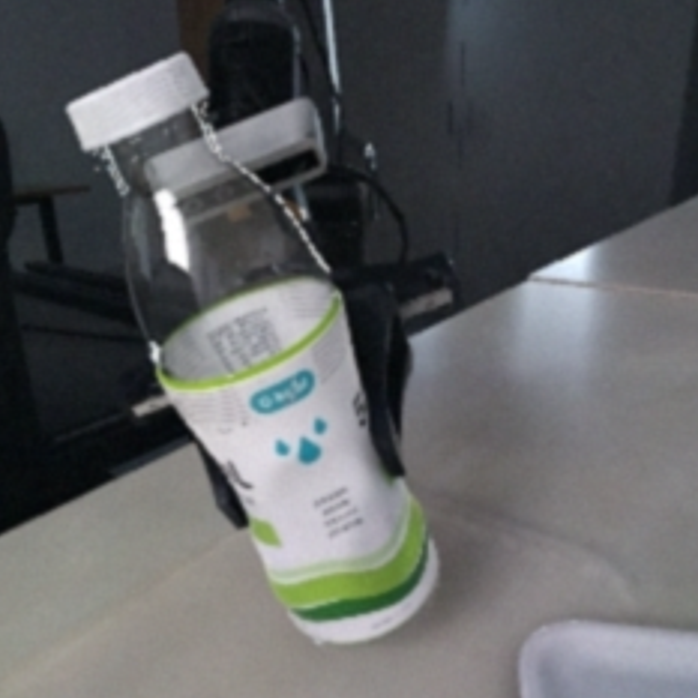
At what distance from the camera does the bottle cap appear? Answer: 17.6 centimetres
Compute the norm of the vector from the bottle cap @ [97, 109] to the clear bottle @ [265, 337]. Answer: 7.8 centimetres
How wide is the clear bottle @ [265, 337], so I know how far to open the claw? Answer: 6.0 centimetres
